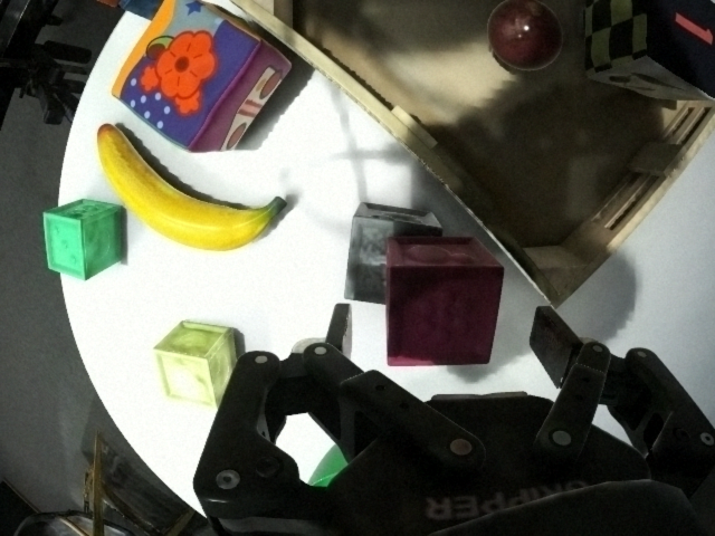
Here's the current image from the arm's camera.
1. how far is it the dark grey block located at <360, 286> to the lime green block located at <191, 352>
151 millimeters.
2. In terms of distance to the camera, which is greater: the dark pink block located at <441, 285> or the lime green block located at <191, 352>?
The lime green block.
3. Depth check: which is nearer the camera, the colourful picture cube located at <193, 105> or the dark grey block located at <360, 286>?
The colourful picture cube.
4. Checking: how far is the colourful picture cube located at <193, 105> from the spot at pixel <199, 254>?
144 millimeters.
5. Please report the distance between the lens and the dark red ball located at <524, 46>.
170 millimeters.
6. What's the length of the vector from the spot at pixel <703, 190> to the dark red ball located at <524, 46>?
240 millimeters.
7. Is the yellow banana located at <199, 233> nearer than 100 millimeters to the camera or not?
Nope.
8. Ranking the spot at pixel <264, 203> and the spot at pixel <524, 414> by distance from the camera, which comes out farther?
The spot at pixel <264, 203>.
